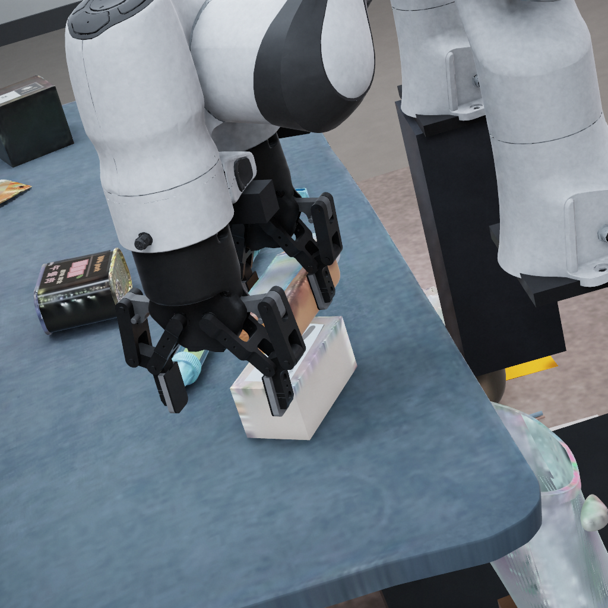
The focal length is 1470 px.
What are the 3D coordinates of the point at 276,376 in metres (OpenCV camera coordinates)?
(-0.021, 0.055, 1.118)

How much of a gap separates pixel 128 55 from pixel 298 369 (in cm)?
39.7

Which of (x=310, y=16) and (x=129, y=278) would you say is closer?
(x=310, y=16)

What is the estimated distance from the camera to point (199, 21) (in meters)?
1.06

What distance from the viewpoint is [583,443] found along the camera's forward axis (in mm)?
2203

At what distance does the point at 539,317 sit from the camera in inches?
79.34

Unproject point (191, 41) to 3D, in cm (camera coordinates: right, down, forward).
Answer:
(-8.1, -18.9, 105.9)

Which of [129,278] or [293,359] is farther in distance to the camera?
[129,278]

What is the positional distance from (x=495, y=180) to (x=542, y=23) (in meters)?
0.56

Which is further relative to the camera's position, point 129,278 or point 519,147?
point 129,278

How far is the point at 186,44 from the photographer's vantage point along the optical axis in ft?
3.37

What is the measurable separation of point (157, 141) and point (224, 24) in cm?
10.0

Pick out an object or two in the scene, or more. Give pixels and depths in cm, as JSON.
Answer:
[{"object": "black box", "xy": [38, 101], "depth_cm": 211.7}, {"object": "orange spout pouch", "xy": [7, 190], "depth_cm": 202.4}]

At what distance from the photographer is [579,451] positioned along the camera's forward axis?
7.178 ft

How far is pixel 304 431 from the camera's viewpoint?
4.252ft

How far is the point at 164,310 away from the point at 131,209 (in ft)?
0.36

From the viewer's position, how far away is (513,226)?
144.2cm

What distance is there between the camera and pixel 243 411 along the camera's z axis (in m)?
1.31
